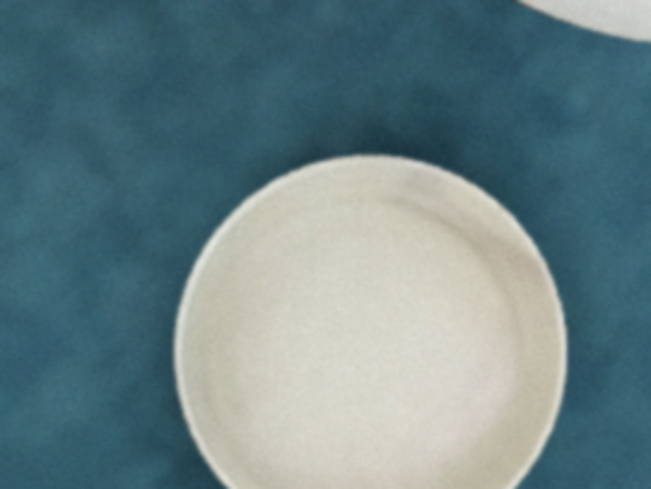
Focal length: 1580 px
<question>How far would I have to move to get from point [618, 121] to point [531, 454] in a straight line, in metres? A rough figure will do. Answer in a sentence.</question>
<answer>I'd say 0.14 m.</answer>
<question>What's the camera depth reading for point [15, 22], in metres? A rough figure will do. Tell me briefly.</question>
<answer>Close to 0.54 m.</answer>
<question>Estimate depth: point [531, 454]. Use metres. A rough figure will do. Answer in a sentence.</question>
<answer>It's 0.47 m away.</answer>
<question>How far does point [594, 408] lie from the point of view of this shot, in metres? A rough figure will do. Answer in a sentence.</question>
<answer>It's 0.54 m away.</answer>
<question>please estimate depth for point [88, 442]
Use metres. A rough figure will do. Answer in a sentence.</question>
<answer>It's 0.52 m away.</answer>
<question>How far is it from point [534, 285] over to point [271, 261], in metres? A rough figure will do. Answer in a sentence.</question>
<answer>The distance is about 0.09 m.</answer>
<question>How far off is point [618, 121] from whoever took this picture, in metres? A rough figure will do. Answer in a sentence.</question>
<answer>I'd say 0.56 m.</answer>
